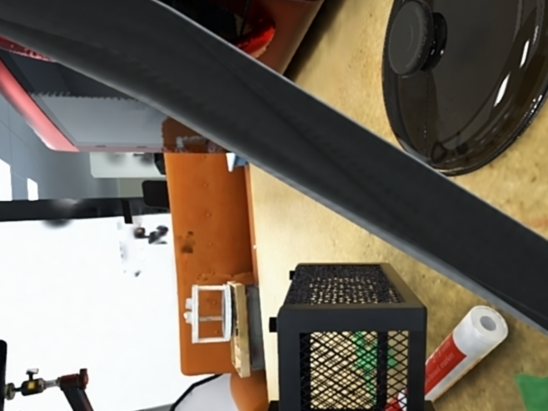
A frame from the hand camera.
[request] I'm wondering how far the surface at (238, 331) is from the black mesh box at (401, 312).
[reply] 187.9cm.
[request] Is the gap between the camera and the black mesh box at (401, 312) smaller than 20cm? Answer yes or no.
[reply] Yes.
[request] Less than 40cm from the camera: is that where the red white marker at (449, 363) is? Answer yes or no.
[reply] Yes.
[request] So how far away from us is the surface at (146, 109) in this picture?
[reply] 48.9cm.
[request] I'd like the distance from the camera to the surface at (71, 93).
[reply] 44.4cm.
[request] how much further back is the surface at (251, 314) compared to the surface at (458, 367)
[reply] 174.8cm.
[request] The surface at (71, 93) to the red white marker at (449, 363), how far?
[reply] 42.7cm.
[request] How far is the surface at (238, 331) from me, looking through this camera?
[reply] 193.1cm.
